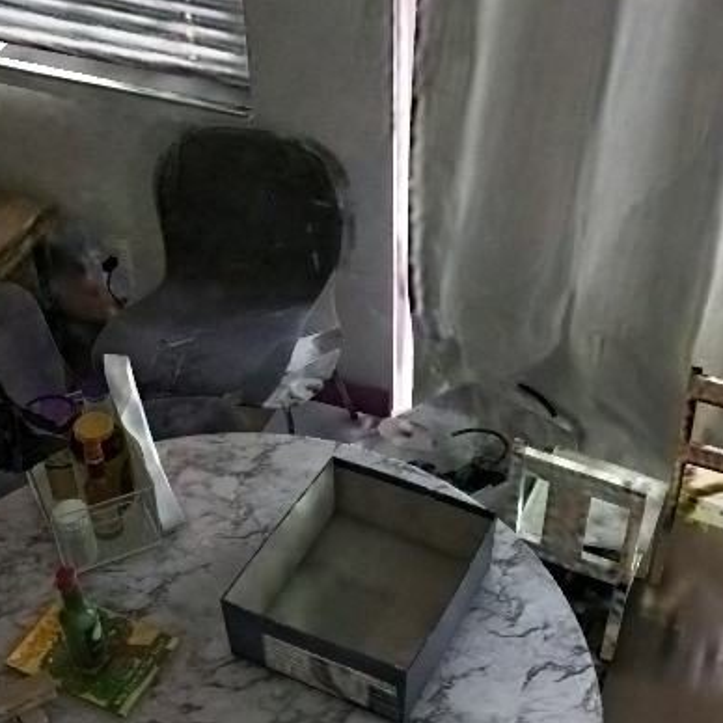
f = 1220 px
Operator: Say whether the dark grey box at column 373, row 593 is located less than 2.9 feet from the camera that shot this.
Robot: no
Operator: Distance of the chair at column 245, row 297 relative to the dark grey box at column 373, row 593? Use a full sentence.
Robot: The estimated distance from the chair at column 245, row 297 to the dark grey box at column 373, row 593 is 4 feet.
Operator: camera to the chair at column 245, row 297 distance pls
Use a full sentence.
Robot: From the lens, the chair at column 245, row 297 is about 9 feet away.
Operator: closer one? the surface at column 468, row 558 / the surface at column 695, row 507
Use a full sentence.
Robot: When the surface at column 468, row 558 and the surface at column 695, row 507 are compared by distance to the camera, the closer is the surface at column 468, row 558.
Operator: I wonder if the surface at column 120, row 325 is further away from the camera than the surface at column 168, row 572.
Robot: yes
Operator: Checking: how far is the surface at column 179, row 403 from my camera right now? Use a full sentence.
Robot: Relative to the camera, the surface at column 179, row 403 sits at a depth of 8 feet.
